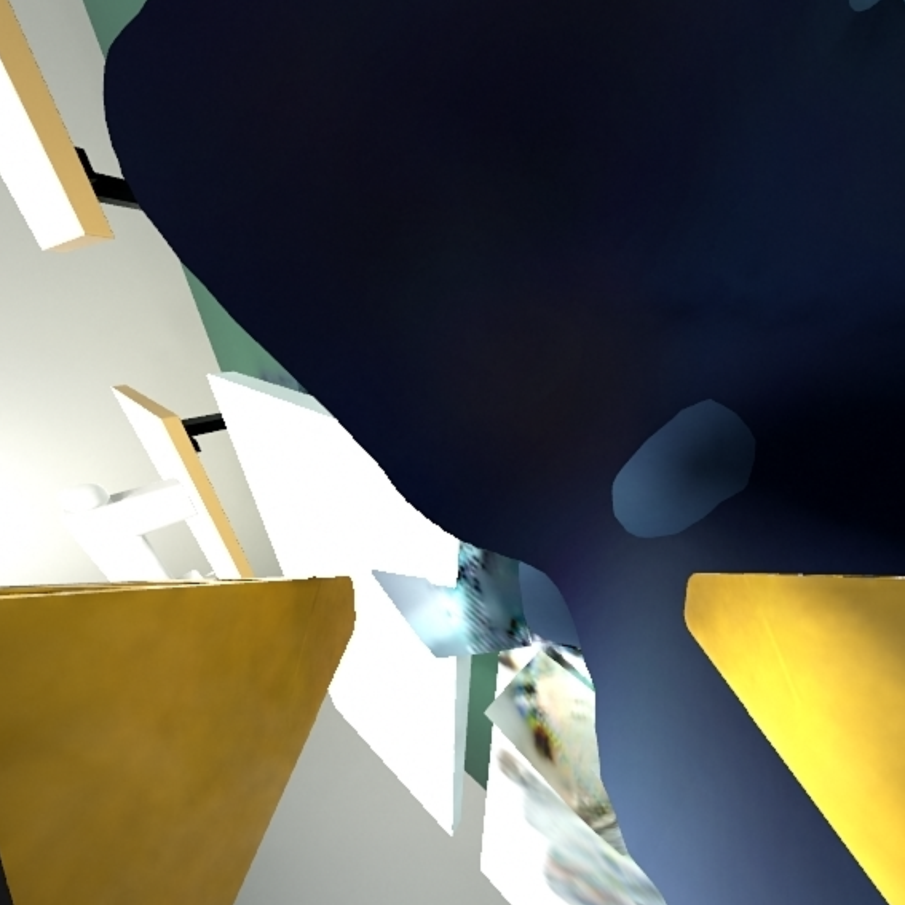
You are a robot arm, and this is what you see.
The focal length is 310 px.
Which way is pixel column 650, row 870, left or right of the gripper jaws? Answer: right
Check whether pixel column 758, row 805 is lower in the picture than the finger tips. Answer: yes
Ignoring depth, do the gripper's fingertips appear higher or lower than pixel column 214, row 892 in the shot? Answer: higher
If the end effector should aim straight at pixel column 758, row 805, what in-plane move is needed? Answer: right by 11.8 centimeters, then down by 12.2 centimeters
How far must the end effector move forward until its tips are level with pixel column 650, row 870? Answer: 6.7 centimeters
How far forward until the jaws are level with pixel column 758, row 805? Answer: 4.4 centimeters
